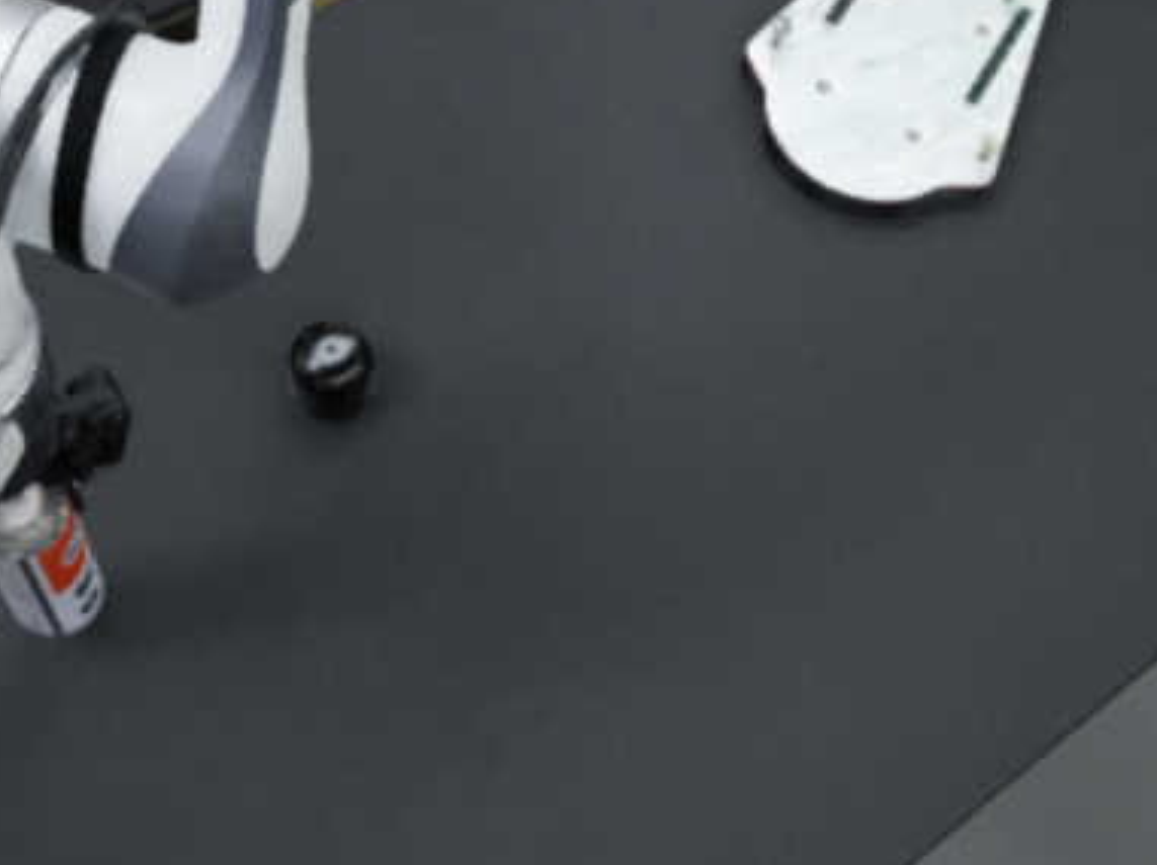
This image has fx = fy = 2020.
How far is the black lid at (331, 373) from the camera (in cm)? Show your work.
True size ≈ 6.4 cm
Edge pixels: (331, 319), (331, 421)
Size in the image = 421 − 319 = 102 px
Distance = focal length × true size ÷ size in the image = 2020 × 6.4 ÷ 102 = 126.7 cm
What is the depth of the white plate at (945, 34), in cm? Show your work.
True size ≈ 17.0 cm
Edge pixels: (786, 6), (1020, 88)
Size in the image = √((1020 − 786)² + (88 − 6)²) = 248 px
Distance = focal length × true size ÷ size in the image = 2020 × 17.0 ÷ 248 = 138.5 cm
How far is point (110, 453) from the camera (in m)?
1.007
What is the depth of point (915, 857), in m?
1.205
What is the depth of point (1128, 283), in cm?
136.6
